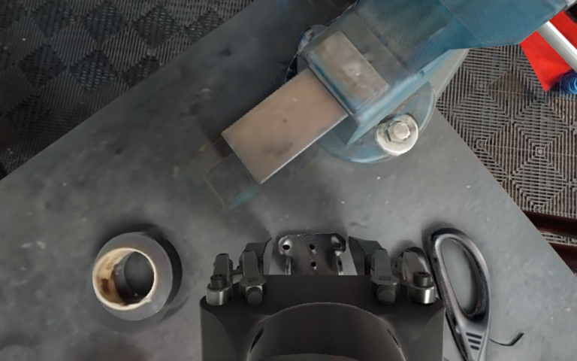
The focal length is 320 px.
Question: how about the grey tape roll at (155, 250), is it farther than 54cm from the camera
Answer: nope

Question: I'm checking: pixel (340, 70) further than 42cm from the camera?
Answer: nope

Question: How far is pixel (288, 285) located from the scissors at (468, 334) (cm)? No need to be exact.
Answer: ~16cm

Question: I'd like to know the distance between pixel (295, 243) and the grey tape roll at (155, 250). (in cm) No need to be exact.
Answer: ~10cm

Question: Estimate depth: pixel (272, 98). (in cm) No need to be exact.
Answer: ~19cm

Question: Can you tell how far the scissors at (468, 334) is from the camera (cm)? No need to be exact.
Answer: ~22cm

